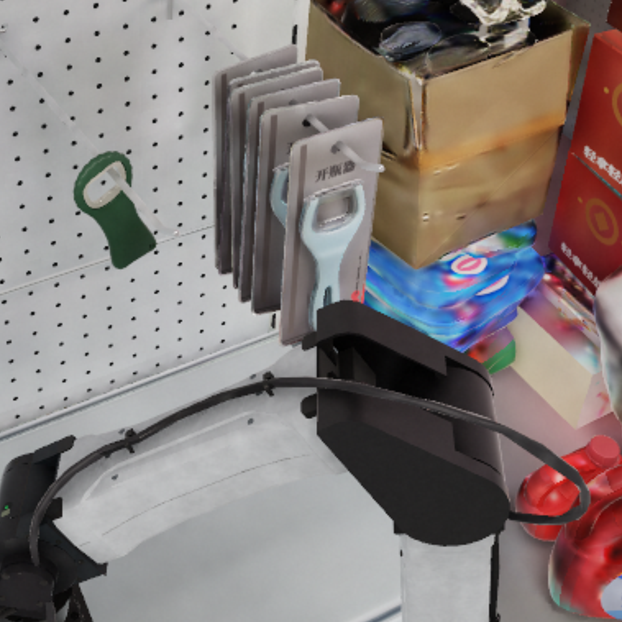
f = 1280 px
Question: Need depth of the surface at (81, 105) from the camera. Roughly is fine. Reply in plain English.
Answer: Seen from the camera, the surface at (81, 105) lies at a depth of 104 centimeters.

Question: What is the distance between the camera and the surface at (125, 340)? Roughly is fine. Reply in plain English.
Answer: From the lens, the surface at (125, 340) is about 125 centimeters away.

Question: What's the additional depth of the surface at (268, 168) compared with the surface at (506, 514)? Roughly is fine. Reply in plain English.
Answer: From the viewpoint, the surface at (268, 168) is farther than the surface at (506, 514) by approximately 19 centimeters.

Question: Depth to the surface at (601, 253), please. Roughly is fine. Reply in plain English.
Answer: Seen from the camera, the surface at (601, 253) lies at a depth of 242 centimeters.

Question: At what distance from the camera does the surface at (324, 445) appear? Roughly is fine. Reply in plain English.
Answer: From the look of it, the surface at (324, 445) is 69 centimeters from the camera.

